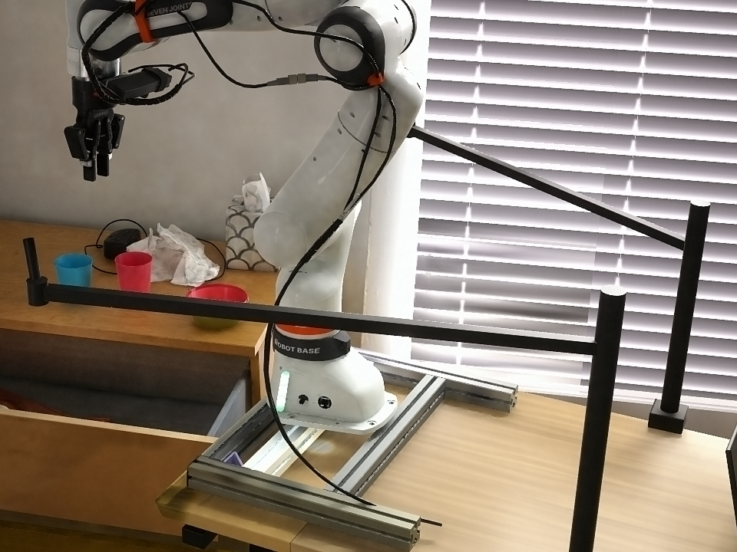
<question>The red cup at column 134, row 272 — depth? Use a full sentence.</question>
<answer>The z-distance from the camera to the red cup at column 134, row 272 is 257 cm.</answer>
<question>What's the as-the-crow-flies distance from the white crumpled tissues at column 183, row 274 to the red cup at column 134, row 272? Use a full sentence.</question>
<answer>The white crumpled tissues at column 183, row 274 and the red cup at column 134, row 272 are 16 cm apart.</answer>
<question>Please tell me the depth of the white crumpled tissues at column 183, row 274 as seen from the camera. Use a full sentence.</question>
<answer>Measured from the camera, the white crumpled tissues at column 183, row 274 are 271 cm away.</answer>
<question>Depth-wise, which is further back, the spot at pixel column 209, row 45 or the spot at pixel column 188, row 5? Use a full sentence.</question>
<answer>Between the spot at pixel column 209, row 45 and the spot at pixel column 188, row 5, the one lying at greater depth is the spot at pixel column 209, row 45.</answer>
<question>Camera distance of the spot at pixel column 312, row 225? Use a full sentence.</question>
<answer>From the look of it, the spot at pixel column 312, row 225 is 198 cm from the camera.</answer>
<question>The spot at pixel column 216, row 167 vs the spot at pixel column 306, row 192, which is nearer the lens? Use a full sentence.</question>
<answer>Of the spot at pixel column 306, row 192 and the spot at pixel column 216, row 167, the one nearer the lens is the spot at pixel column 306, row 192.</answer>
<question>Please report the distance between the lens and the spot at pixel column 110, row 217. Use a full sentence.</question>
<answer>The image puts the spot at pixel column 110, row 217 at a depth of 299 cm.</answer>
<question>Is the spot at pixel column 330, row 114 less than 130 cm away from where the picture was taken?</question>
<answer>No</answer>
